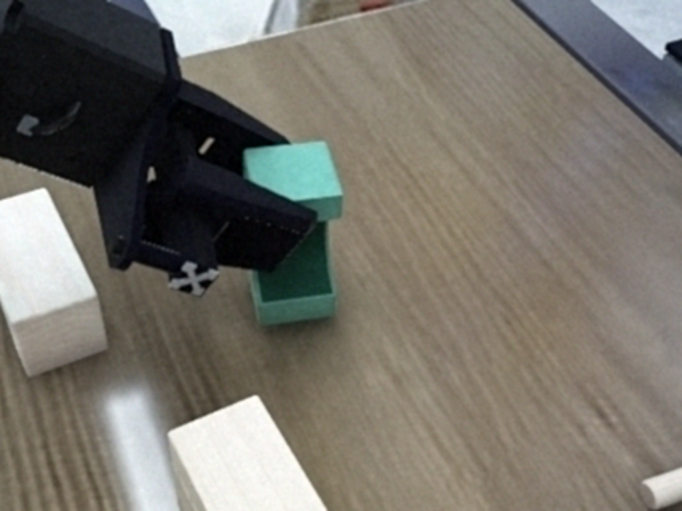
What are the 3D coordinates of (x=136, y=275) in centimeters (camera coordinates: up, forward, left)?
(-0.8, 37.0, 7.7)

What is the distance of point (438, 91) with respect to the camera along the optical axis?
1.505 ft

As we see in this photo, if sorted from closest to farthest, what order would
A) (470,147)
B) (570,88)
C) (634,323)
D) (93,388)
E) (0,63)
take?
(0,63) < (93,388) < (634,323) < (470,147) < (570,88)

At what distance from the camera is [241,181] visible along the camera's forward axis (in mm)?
296

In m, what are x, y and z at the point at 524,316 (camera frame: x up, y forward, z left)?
(-0.023, 0.362, -0.068)

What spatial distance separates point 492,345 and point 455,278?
0.03 metres

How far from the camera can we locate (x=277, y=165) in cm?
32.1

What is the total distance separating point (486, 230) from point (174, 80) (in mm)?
167

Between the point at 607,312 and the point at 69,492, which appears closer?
the point at 69,492

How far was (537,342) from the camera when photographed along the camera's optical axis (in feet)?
1.16

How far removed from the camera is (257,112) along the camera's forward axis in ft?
1.45

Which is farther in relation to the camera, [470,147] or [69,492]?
[470,147]

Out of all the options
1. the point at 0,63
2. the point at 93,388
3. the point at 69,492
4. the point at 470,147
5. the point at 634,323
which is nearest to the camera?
the point at 0,63

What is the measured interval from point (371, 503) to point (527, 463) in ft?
0.18

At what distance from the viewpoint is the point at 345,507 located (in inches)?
11.97

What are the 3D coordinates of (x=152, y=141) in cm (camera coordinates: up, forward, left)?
(3.2, 27.1, 5.2)

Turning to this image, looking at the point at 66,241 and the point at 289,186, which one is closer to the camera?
the point at 289,186

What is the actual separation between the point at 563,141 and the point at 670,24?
162.3cm

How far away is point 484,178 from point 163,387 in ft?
0.55

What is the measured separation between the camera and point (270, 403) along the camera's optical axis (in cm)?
33.1

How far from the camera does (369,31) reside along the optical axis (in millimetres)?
493

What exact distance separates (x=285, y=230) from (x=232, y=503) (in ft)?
0.30

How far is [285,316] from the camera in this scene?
13.73 inches
